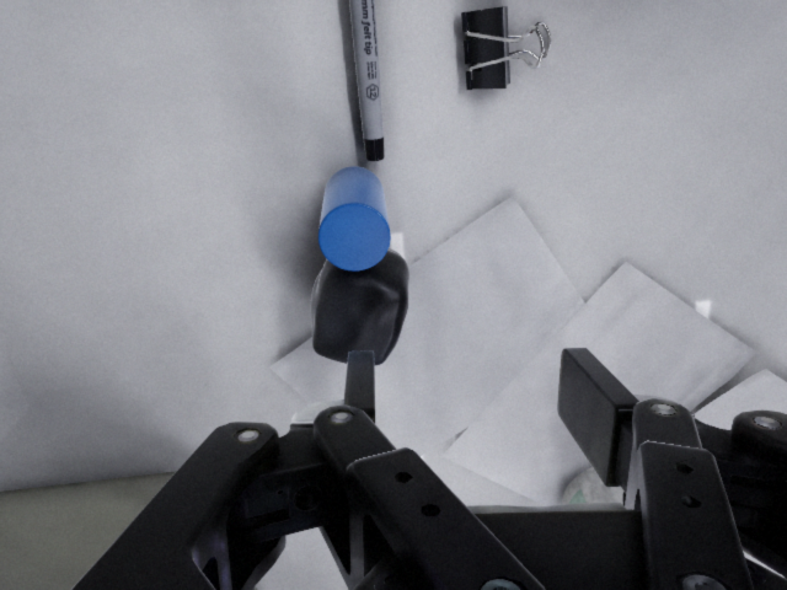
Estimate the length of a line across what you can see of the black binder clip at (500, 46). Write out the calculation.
Physical size ≈ 4.1 cm
Edges: (463, 50), (550, 43)
Size in pixels = sqrt((550 - 463)^2 + (50 - 43)^2) = 87 px
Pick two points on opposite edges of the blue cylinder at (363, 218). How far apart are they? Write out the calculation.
Physical size ≈ 2.7 cm
Edges: (321, 218), (388, 218)
Size in pixels = 388 - 321 = 67 px
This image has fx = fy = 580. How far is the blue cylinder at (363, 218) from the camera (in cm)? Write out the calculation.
Distance from the camera = focal length * physical size / size in pixels = 580 * 2.7 / 67 = 23.4 cm
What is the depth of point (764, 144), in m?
0.291
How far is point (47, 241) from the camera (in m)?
0.292
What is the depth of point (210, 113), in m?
0.269
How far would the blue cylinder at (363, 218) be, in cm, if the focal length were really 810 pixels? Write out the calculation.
Distance from the camera = focal length * physical size / size in pixels = 810 * 2.7 / 67 = 32.6 cm
